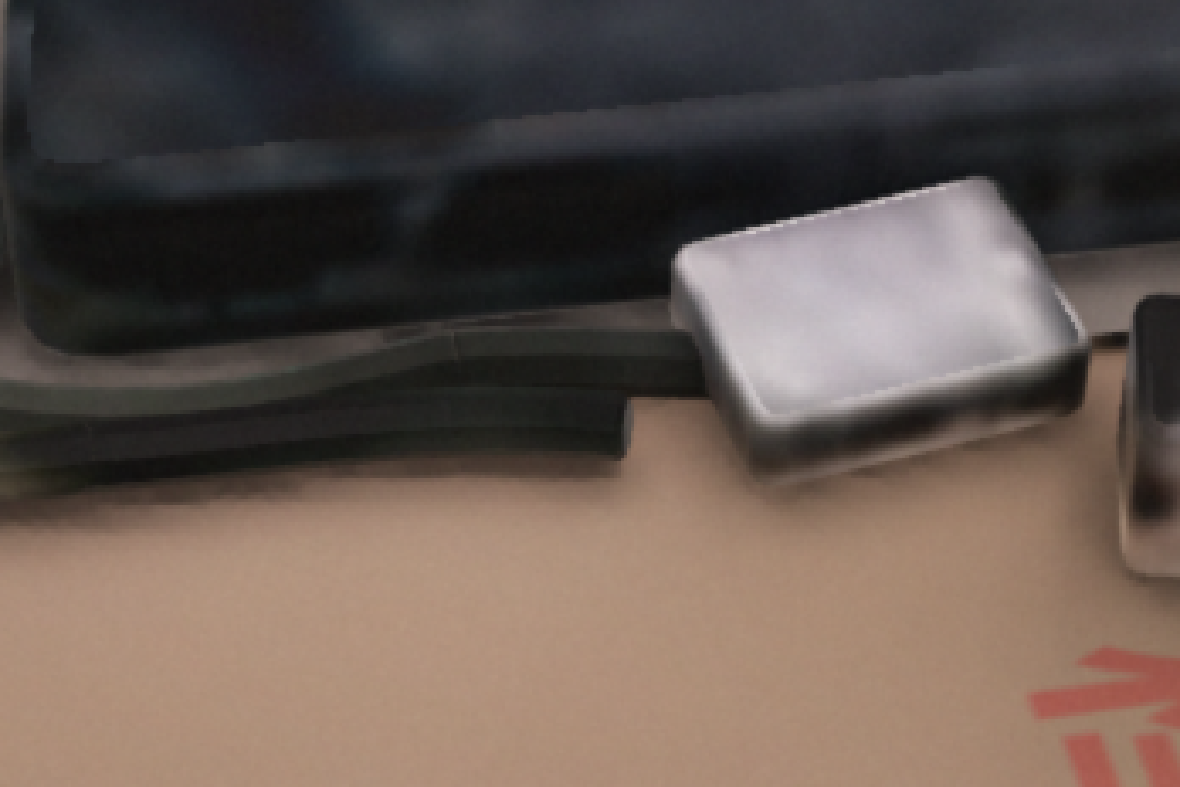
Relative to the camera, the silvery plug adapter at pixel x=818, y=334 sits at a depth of 0.76 m.
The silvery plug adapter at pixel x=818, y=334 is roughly 0.05 m across.
